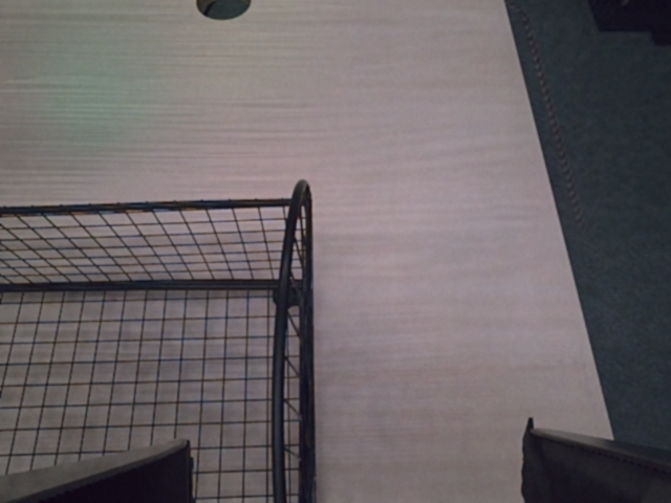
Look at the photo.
### Let me know the depth of the black wire basket seen at [287, 289]. Give it in millimetres. Just the number.
155

### I'm trying to figure out if the surface at [603, 459] or the surface at [243, 456] is closer to the camera. Which?
surface at [603, 459]

### How far is it from the black wire basket seen at [287, 289] over to the surface at [278, 328]? Give it in millimetres. Just the number.
12

### What's the range from the camera to the surface at [66, 471]? Give it in millimetres. Just the number.
53

### Which of the two, the surface at [278, 328] or the surface at [124, 208], is further from the camera?
surface at [124, 208]

### I'm wondering how far the surface at [243, 456] is from the surface at [163, 477]. Give it in millimetres. Just the number.
228

